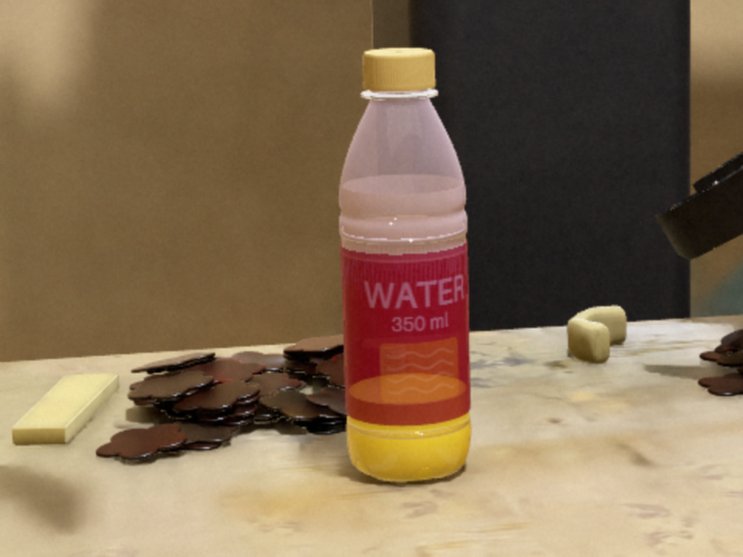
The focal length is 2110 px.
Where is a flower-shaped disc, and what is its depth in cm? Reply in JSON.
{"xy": [293, 410], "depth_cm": 98.4}
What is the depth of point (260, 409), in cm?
99.4
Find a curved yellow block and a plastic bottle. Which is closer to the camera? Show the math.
Curved yellow block: pixel (596, 336), depth: about 109.1 cm
Plastic bottle: pixel (412, 294), depth: about 88.1 cm
Comparison: 88.1 < 109.1
Closer: plastic bottle
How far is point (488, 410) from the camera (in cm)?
101.5
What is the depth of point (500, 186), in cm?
126.2
